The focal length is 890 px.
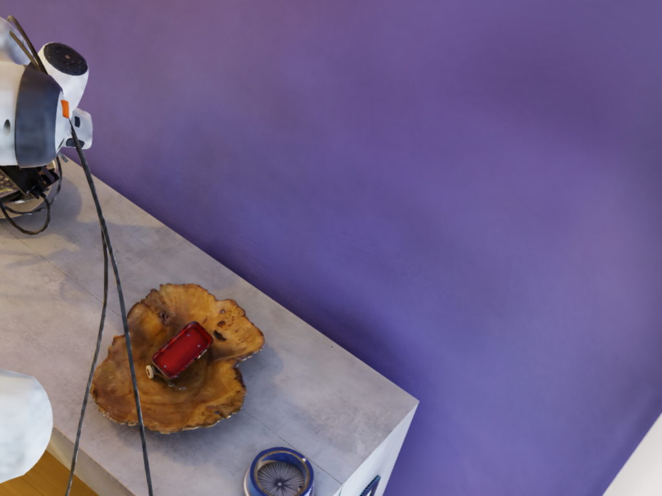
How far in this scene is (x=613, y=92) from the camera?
1.073m

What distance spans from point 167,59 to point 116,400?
1.874 feet

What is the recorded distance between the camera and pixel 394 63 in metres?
1.237

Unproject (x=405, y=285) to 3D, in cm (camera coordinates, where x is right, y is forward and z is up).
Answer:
(11.9, 143.4, -6.1)

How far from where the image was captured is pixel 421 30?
3.893 ft

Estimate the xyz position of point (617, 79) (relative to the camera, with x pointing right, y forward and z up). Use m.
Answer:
(0.342, 1.063, 0.201)

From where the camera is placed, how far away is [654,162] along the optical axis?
108.6 centimetres

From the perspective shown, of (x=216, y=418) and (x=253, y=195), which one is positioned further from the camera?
(x=253, y=195)

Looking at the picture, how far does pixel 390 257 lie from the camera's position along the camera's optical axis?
4.666 feet

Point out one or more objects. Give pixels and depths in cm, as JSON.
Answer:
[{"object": "red toy wagon", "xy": [192, 347], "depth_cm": 143.1}, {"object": "blue masking tape", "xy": [283, 454], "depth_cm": 133.2}]

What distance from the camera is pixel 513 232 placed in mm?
1259

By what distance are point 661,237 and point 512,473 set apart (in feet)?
1.810

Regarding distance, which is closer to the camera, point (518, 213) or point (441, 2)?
point (441, 2)

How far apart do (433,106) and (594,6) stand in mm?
271

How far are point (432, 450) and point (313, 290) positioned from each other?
1.174ft

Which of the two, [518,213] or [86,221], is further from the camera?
[86,221]

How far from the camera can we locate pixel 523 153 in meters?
1.187

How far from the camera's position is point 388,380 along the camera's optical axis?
151.3cm
